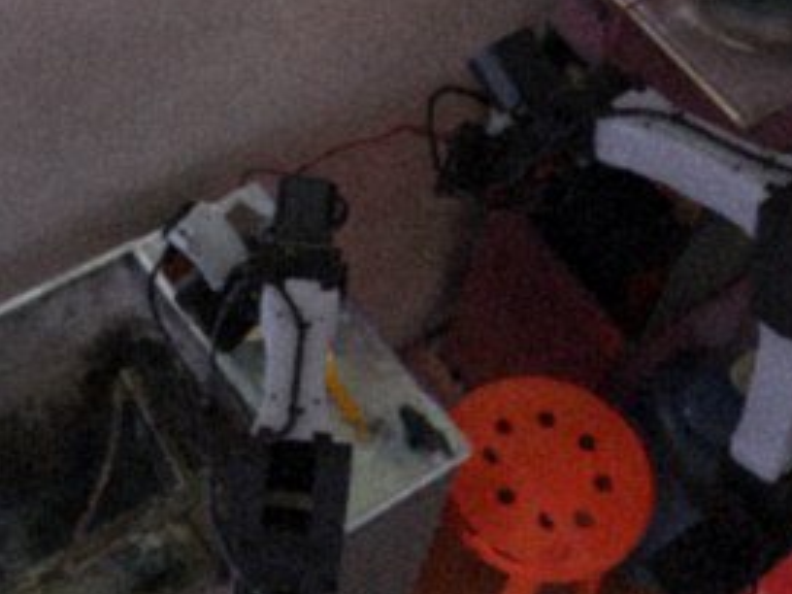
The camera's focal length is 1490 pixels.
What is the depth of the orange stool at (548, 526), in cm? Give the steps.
True size ~ 25.1 cm
Endpoints: (460, 537), (651, 514)
Size in pixels = sqrt((651 - 460)**2 + (537 - 514)**2) = 192 px
Distance = focal length * true size / size in pixels = 1490 * 25.1 / 192 = 194.8 cm
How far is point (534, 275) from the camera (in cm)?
211.3
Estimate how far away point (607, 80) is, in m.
1.316
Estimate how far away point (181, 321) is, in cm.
155.4
